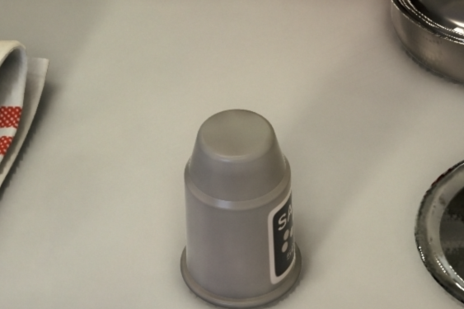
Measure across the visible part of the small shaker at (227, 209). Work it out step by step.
Physical size ≈ 4.0 cm
Edges: (184, 209), (292, 209)
Size in pixels = 292 - 184 = 108 px
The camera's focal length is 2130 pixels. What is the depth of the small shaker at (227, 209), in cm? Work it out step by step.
Depth = focal length · physical size / size in pixels = 2130 · 4.0 / 108 = 78.9 cm
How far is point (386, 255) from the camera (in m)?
0.82
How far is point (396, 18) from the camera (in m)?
0.90
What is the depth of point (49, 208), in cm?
84.6
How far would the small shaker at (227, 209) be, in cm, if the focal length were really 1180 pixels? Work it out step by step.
Depth = focal length · physical size / size in pixels = 1180 · 4.0 / 108 = 43.7 cm
